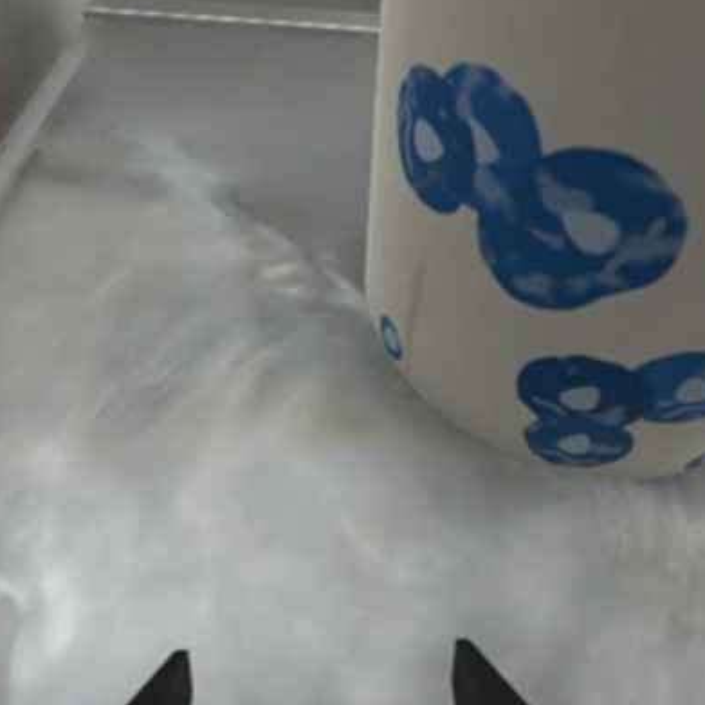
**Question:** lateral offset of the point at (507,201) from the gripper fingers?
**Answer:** right 48mm

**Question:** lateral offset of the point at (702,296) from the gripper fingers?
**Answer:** right 92mm

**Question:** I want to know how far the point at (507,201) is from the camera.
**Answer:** approx. 151mm

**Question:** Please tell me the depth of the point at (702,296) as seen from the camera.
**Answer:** approx. 142mm

